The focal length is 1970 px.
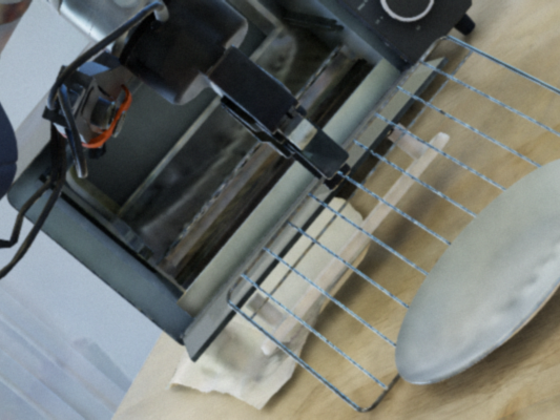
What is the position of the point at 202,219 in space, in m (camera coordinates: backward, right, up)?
(-1.666, -0.066, -0.008)

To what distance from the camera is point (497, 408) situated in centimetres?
107.5

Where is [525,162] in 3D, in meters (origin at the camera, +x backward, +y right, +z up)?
(-1.298, 0.162, 0.032)

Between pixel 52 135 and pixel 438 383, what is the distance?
13.99 inches

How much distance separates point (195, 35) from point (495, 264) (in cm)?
25.7

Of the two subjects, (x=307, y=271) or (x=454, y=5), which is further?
(x=454, y=5)

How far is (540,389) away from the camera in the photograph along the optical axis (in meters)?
1.049

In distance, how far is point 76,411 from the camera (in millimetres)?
2638

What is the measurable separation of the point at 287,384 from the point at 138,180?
0.425 metres

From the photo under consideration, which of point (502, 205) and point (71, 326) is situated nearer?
point (502, 205)

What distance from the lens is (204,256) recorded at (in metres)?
1.652

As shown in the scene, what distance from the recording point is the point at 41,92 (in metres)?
2.782

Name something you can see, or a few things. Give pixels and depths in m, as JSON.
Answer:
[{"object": "wire oven rack", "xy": [250, 318], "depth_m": 1.330}, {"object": "white plate", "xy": [513, 272], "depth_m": 1.177}]

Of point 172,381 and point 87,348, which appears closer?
point 172,381

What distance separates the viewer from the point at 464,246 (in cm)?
123.5

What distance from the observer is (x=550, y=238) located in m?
1.167

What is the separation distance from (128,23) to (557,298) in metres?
0.311

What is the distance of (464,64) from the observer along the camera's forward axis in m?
1.553
